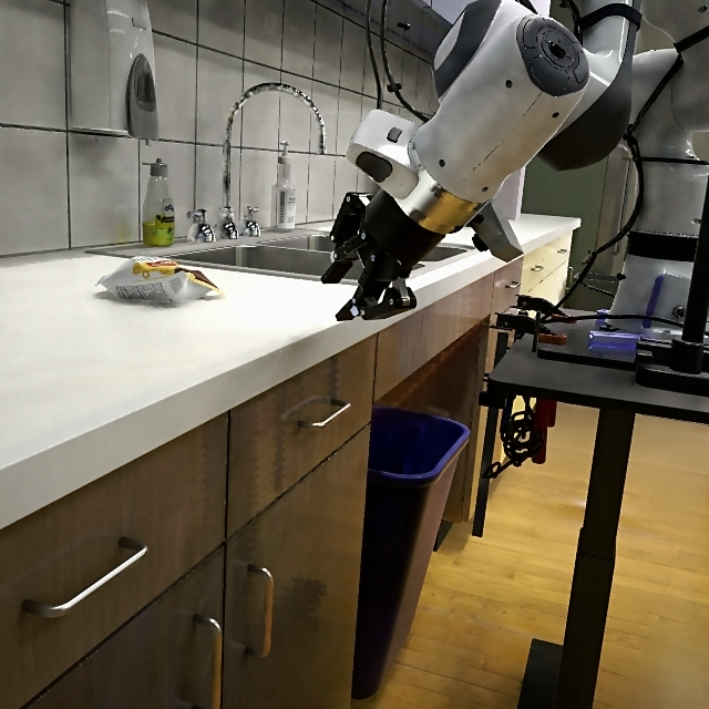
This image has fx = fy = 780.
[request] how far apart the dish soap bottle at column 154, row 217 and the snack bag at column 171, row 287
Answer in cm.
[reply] 57 cm
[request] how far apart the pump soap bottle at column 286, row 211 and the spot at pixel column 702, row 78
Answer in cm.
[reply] 112 cm
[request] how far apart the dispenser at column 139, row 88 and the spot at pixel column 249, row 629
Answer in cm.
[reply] 92 cm
